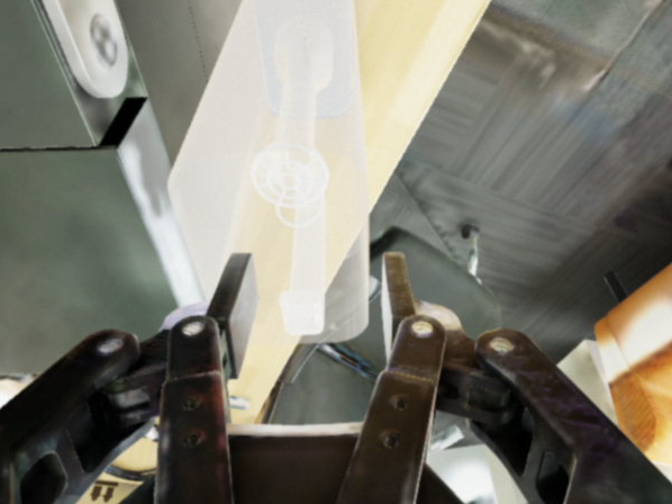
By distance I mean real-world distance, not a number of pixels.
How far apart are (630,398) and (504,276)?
1.776 ft

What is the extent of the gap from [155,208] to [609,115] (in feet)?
4.682

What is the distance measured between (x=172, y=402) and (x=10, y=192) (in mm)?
117

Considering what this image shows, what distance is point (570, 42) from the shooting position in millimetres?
1158

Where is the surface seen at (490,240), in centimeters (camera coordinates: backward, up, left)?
(-163.9, 4.1, -52.5)

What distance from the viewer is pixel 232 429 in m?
0.100

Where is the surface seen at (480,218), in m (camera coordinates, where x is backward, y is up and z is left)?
(-1.570, 0.109, -0.471)

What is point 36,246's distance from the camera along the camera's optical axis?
187 mm

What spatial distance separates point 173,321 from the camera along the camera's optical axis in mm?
136

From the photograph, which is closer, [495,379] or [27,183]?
[495,379]

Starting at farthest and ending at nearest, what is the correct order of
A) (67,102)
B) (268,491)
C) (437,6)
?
(437,6) → (67,102) → (268,491)

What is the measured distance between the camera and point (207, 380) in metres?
0.102

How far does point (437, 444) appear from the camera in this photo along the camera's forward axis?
3.662 feet

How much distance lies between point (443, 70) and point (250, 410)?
0.717 metres

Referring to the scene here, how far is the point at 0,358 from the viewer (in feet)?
0.791

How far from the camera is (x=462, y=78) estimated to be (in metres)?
1.227

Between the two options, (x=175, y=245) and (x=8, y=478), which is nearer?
(x=8, y=478)
